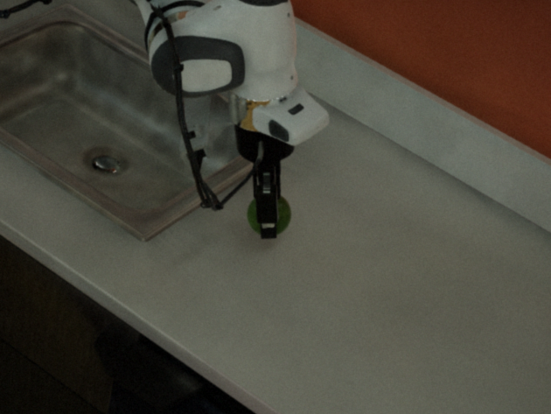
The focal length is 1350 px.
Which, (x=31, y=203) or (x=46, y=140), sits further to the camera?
(x=46, y=140)

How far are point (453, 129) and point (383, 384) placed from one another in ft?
1.66

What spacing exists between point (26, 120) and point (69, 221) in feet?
1.30

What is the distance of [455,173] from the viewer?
207.6cm

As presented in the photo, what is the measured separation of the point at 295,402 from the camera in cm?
163.8

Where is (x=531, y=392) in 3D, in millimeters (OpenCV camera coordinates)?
(329, 239, 1738)

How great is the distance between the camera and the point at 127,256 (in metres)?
1.78

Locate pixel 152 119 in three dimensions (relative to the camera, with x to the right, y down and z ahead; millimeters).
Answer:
(-198, -141, 2176)

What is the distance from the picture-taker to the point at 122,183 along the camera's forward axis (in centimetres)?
208.3

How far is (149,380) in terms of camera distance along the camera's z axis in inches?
65.87

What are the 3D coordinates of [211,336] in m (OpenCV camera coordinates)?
(-0.081, 0.163, 1.697)

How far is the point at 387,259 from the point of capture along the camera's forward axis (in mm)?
1889

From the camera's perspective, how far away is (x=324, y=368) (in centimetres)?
169.5

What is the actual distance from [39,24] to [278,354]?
76.9cm

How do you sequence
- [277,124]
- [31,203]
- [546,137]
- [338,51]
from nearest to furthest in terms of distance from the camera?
[277,124] < [31,203] < [546,137] < [338,51]

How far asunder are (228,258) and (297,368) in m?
0.21

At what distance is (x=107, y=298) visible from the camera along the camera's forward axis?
1.72 m

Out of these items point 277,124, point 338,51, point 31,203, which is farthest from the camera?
point 338,51

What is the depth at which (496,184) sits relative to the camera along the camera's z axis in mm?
2039

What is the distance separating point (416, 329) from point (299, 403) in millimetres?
229

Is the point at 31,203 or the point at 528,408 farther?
the point at 31,203

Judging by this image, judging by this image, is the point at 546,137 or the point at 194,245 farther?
the point at 546,137

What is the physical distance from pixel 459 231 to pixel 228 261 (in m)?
0.37
